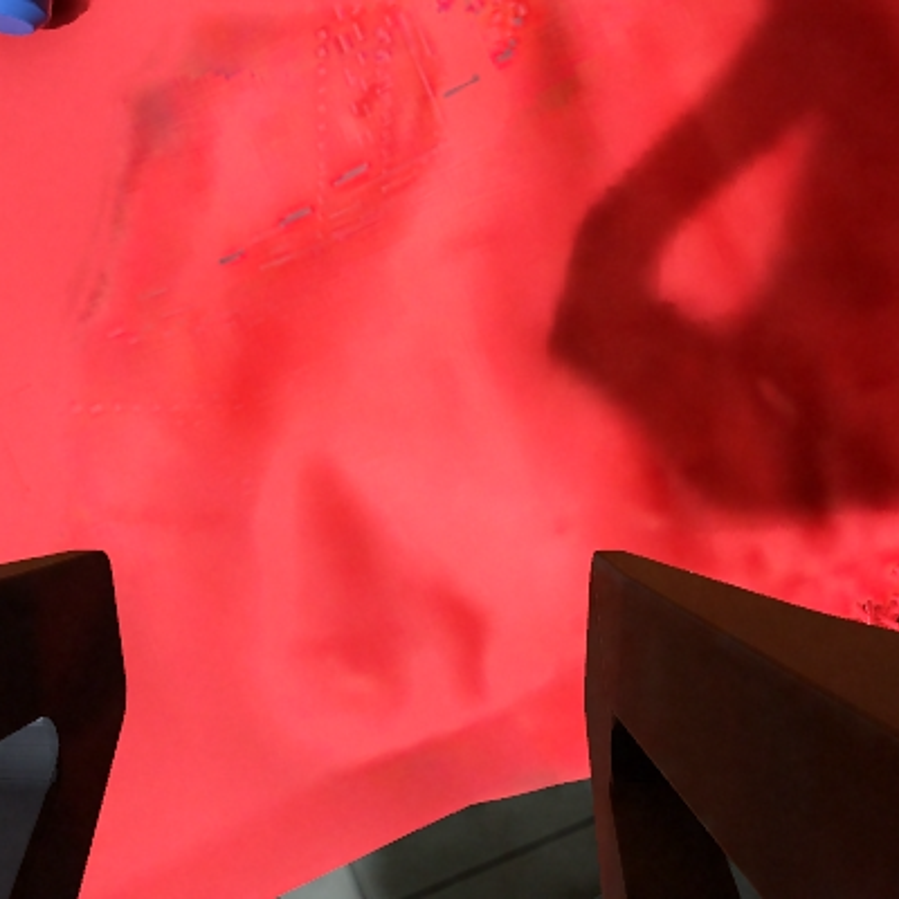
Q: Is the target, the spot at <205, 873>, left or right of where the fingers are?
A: left
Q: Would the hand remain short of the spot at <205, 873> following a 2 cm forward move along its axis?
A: Yes.
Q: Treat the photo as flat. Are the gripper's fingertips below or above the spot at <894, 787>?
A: Above.
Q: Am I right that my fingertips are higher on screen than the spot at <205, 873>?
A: Yes.
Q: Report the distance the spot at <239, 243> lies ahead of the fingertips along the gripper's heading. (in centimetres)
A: 7.9
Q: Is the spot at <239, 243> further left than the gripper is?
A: Yes.
